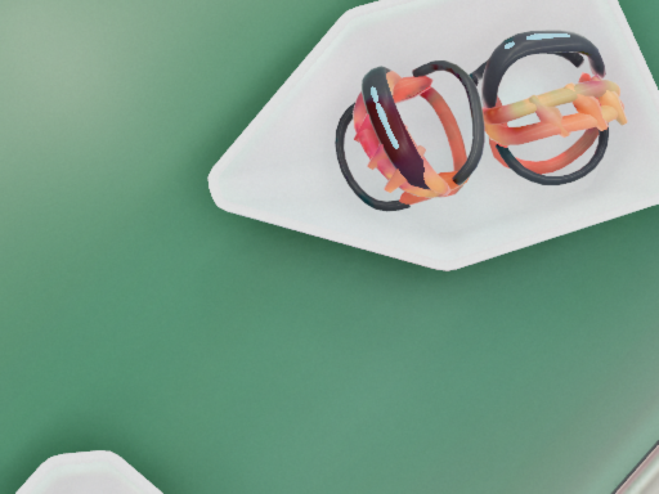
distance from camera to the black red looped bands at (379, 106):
295 mm
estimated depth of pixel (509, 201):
329 mm
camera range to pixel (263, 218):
296 mm
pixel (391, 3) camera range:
318 mm
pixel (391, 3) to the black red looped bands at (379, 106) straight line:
41 mm
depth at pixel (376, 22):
320 mm
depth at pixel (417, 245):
305 mm
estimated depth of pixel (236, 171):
303 mm
